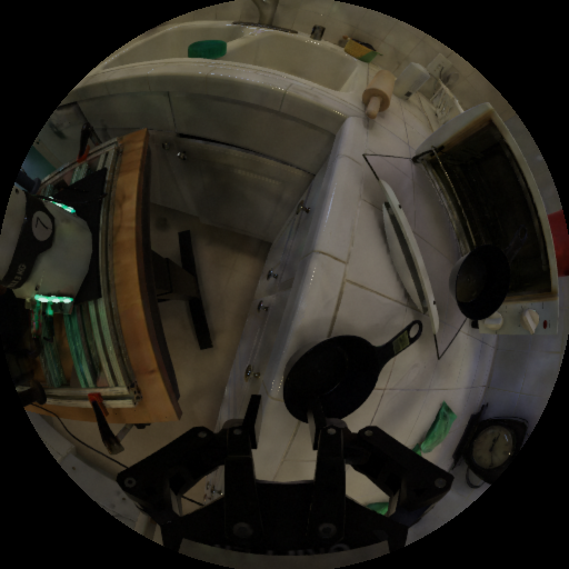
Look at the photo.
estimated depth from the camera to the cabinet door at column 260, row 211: 71.9 centimeters
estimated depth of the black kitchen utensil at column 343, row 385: 18.4 centimeters
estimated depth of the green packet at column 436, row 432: 20.5 centimeters
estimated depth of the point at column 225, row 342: 102.2 centimeters
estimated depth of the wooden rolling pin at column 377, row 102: 22.5 centimeters
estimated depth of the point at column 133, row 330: 24.9 centimeters
